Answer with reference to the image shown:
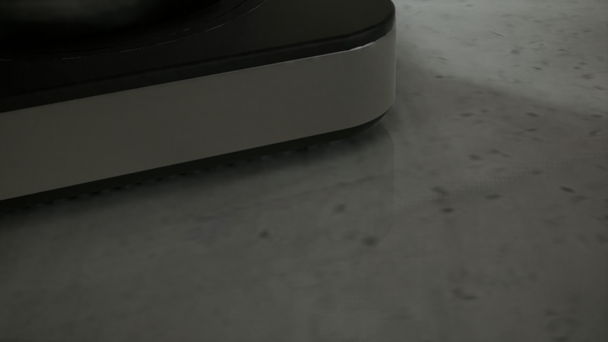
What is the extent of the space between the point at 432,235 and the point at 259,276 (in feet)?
0.164

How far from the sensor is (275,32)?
29.6cm

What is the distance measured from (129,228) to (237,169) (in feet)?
0.139

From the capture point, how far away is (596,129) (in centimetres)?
32.3

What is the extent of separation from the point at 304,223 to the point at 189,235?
0.107ft

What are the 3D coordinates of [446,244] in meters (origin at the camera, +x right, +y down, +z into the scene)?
(0.039, 0.020, 0.271)

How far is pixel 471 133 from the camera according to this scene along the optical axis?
0.323 m

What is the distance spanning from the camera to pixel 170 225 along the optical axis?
0.931ft

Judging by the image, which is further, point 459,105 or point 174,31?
point 459,105

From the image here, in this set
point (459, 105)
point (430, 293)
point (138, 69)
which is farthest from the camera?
point (459, 105)

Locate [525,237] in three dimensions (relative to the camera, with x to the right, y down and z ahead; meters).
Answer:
(0.060, 0.018, 0.273)

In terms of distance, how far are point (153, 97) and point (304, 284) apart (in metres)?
0.069

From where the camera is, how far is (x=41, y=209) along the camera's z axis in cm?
29.3

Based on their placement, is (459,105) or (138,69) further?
(459,105)

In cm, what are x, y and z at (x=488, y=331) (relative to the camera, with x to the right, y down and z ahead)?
(4.4, 3.9, 24.0)

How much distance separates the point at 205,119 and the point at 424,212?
6.8 centimetres

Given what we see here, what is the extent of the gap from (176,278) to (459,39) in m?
0.176

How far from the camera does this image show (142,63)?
0.279 metres

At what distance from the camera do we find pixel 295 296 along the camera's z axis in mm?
254

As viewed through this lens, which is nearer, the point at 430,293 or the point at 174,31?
the point at 430,293

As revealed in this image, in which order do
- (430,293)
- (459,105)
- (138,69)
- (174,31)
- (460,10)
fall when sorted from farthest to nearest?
1. (460,10)
2. (459,105)
3. (174,31)
4. (138,69)
5. (430,293)

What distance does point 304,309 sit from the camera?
250mm

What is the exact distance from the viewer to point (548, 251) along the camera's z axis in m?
0.267
